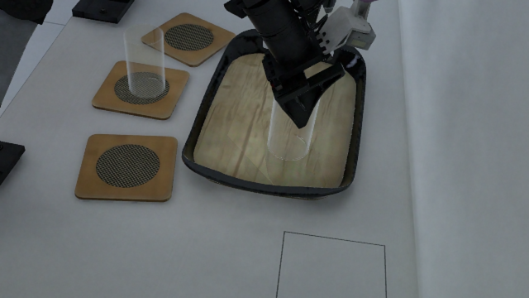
[request] For a 20 centimetres opening, is the square coaster seen at (x=119, y=158) narrow enough?
[reply] Yes
[request] What gripper opening do I need for the clear glass seen at (x=150, y=80)?
[reply] 6.6 centimetres
[request] Distance from the square coaster seen at (x=119, y=158) to the clear glass seen at (x=150, y=80)?
[reply] 16.9 centimetres
